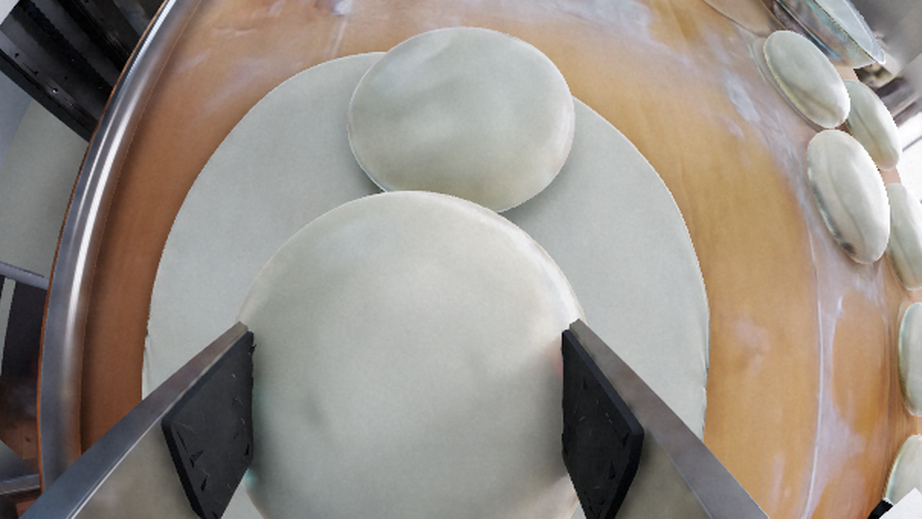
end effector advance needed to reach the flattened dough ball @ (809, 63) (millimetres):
139
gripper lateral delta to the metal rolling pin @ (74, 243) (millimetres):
left: 186
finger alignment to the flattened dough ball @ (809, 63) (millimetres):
right: 306, up: 167
